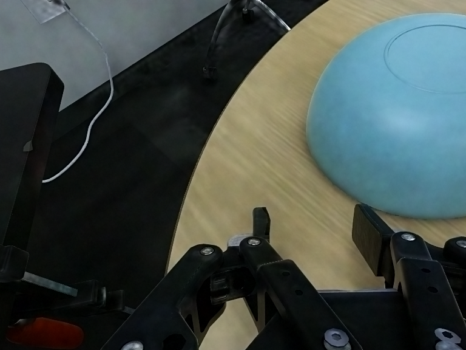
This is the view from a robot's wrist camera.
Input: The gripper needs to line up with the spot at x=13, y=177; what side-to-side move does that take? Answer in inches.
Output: Approximately 7.4 in to the left.
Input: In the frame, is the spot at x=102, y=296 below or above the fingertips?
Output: The spot at x=102, y=296 appears below the fingertips in the frame.
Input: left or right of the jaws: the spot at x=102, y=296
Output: My answer: left.
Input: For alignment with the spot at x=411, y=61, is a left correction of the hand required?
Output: No.
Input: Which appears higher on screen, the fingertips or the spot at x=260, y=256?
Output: The fingertips are higher in the image.
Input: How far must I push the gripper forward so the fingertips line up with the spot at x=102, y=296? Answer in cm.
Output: Roughly 2.1 cm.
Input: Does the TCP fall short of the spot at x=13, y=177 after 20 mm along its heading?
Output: Yes.
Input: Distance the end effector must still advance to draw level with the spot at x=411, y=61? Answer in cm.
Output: Around 6.1 cm to go.
